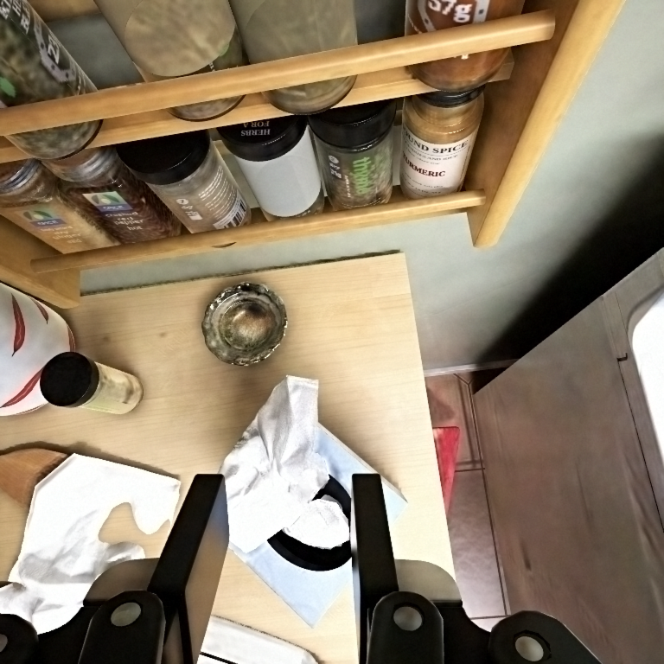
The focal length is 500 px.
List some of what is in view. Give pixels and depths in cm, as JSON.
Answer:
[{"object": "round dish", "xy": [237, 322], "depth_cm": 56.0}]

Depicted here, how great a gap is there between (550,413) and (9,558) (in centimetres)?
73.3

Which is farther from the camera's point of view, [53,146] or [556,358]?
[556,358]

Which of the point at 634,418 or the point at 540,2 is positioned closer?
the point at 540,2

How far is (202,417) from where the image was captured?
54.0 centimetres

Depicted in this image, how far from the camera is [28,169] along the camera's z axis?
0.272m

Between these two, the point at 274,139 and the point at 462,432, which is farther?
the point at 462,432

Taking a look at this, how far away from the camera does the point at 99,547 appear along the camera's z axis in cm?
51.3

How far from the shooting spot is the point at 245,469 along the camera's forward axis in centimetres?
38.2

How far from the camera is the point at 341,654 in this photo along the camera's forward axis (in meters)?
0.471

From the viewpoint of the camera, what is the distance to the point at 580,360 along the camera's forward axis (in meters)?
0.642

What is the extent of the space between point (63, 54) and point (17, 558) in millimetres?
516

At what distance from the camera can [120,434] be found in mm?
544

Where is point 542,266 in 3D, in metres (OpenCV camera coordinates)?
(0.290, -0.090, 0.691)

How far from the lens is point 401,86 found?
23.2cm

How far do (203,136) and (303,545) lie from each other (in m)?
0.322

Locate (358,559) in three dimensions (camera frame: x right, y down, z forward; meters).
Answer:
(0.005, 0.045, 0.099)

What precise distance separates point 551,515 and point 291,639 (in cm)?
54.8
